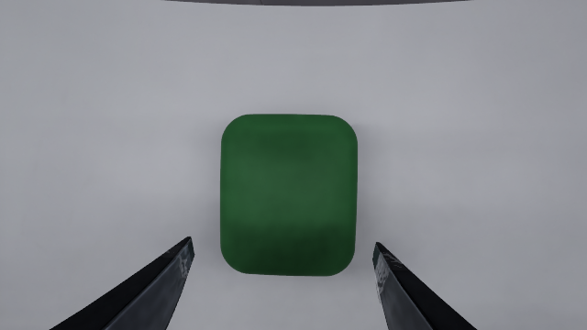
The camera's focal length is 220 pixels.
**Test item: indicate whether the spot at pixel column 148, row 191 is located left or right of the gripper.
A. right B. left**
B. left

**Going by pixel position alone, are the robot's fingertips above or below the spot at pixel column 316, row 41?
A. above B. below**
B. below

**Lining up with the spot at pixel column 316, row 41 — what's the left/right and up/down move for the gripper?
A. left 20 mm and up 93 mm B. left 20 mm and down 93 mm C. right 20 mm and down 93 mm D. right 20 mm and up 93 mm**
D. right 20 mm and up 93 mm

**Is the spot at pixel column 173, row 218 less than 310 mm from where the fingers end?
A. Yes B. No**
A. Yes

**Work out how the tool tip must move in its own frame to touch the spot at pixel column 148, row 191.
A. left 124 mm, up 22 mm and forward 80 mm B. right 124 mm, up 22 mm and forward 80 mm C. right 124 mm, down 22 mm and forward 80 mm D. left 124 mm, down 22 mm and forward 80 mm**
D. left 124 mm, down 22 mm and forward 80 mm

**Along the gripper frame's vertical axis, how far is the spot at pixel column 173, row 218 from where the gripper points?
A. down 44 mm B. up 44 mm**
A. down 44 mm

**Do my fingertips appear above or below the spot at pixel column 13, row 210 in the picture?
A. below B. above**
A. below

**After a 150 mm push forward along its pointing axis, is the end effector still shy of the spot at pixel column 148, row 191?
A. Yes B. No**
B. No

